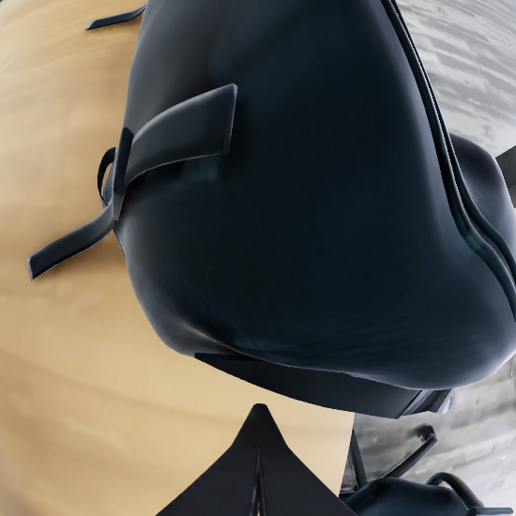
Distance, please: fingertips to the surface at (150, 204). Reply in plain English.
9.0 centimetres away.
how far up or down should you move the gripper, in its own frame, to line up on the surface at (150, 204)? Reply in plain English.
The TCP, moving up or down in the end effector's frame to center on the surface at (150, 204), needs to go 7.8 centimetres up.
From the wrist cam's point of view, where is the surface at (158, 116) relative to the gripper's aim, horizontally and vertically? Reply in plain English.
Approximately 3.6 centimetres to the left and 11.0 centimetres up.
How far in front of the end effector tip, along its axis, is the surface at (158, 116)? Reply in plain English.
It's 1.6 centimetres.
